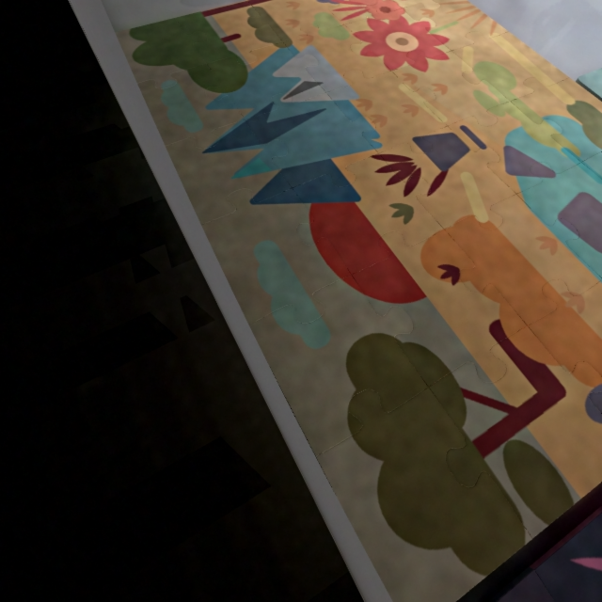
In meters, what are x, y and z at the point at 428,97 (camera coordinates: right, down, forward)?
(0.070, -0.113, 0.182)

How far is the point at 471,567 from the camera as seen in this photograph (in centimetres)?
9.6

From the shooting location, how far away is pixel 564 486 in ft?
0.346

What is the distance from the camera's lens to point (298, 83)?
0.600ft

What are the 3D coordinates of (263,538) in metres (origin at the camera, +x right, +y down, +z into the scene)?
(-0.014, 0.089, 0.123)

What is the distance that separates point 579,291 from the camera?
0.443 ft

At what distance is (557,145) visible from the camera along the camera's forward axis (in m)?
0.170

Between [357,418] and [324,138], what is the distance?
133 millimetres

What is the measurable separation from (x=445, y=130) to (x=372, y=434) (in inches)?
6.14

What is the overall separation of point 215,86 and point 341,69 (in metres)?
0.073

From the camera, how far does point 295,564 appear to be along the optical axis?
0.393 ft

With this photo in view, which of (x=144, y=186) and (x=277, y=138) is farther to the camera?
(x=144, y=186)

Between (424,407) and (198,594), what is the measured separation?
103 millimetres

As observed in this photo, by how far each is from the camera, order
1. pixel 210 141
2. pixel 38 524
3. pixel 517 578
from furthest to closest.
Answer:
1. pixel 210 141
2. pixel 38 524
3. pixel 517 578

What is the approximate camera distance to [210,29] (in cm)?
20.1

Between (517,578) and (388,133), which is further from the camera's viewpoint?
(388,133)

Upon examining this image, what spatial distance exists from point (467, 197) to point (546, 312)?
6.1cm

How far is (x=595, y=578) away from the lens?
0.096 metres

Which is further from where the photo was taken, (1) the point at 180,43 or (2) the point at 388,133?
(1) the point at 180,43

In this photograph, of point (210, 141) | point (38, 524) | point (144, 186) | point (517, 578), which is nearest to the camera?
point (517, 578)

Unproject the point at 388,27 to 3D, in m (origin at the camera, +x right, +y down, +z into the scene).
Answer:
(0.056, -0.173, 0.208)

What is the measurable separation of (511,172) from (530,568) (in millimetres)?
159

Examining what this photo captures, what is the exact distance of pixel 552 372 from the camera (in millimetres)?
121
